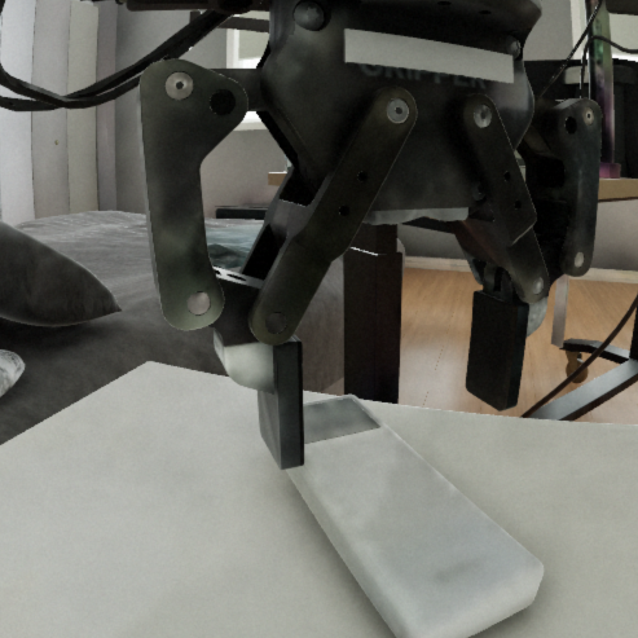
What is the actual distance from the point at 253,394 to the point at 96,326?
2.075 ft

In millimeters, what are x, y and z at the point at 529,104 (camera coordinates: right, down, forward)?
(62, -61, 129)

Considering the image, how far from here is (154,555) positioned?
0.14 metres

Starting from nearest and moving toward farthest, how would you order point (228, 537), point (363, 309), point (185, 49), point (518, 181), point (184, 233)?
point (184, 233) < point (518, 181) < point (228, 537) < point (185, 49) < point (363, 309)

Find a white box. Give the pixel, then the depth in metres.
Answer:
(444, 540), 0.130 metres

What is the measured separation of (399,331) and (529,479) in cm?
60.2

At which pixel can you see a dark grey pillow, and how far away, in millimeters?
(51, 295), 640 millimeters

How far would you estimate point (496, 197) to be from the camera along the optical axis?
0.13m

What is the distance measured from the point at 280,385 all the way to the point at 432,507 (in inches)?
2.49

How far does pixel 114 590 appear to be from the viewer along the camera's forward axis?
128mm

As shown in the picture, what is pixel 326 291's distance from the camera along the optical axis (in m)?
1.27

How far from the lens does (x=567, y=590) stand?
125mm

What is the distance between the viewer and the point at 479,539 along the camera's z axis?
130 millimetres

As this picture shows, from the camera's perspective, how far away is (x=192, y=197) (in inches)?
4.02

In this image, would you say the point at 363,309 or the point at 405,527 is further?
the point at 363,309

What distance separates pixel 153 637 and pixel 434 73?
0.17 meters

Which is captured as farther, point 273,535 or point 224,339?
point 273,535

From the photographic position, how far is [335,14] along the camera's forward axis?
0.10 m

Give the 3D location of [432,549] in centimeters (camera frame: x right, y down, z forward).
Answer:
(3.1, 6.4, 12.7)
